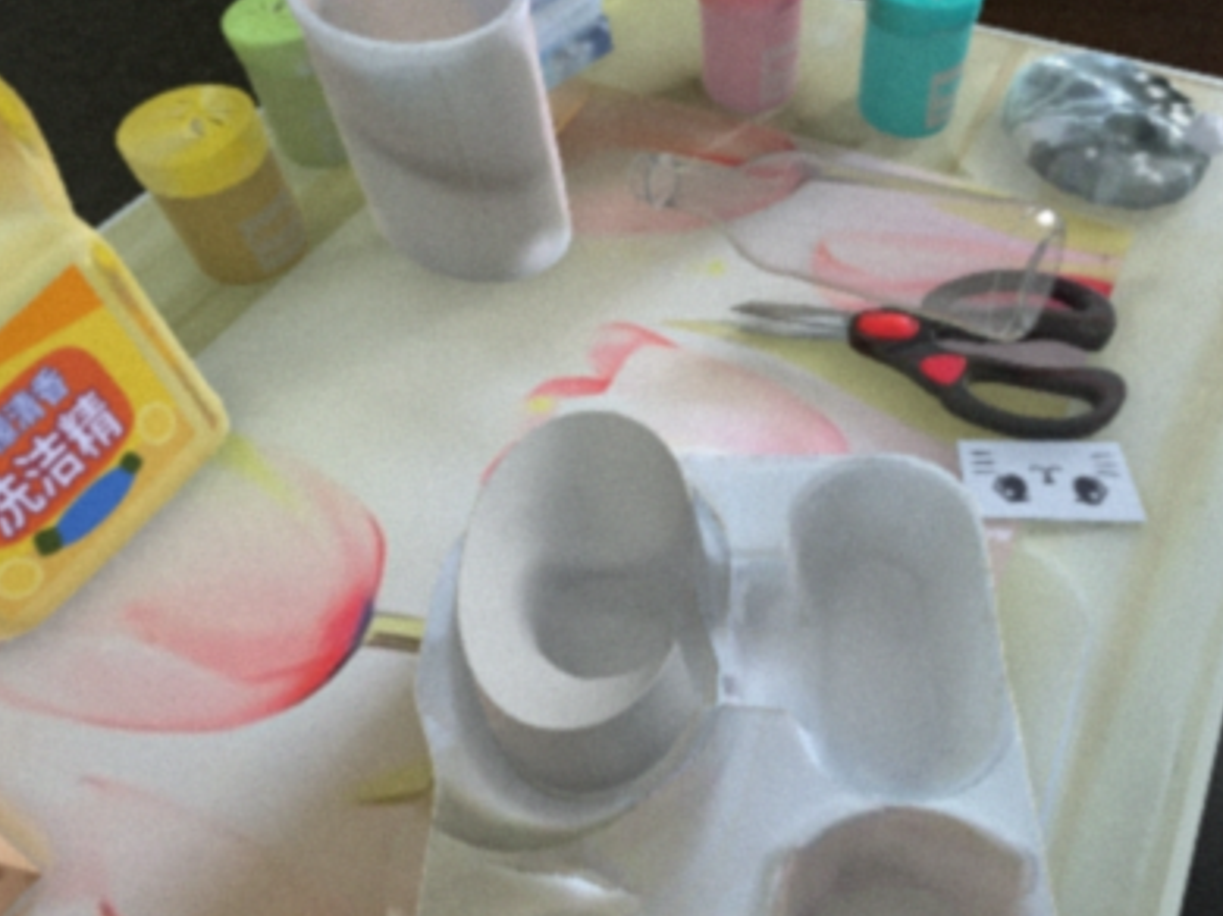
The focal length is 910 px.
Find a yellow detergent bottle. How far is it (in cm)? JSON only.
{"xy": [64, 399], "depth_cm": 33.3}
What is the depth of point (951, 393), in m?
0.404
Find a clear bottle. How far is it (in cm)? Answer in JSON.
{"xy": [920, 227], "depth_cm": 38.8}
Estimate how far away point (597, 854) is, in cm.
26.5
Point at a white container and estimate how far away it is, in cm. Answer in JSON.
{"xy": [418, 20], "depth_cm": 46.4}
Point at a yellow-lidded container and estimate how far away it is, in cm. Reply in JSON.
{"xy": [258, 214], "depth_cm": 45.0}
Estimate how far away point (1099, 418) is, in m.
0.393
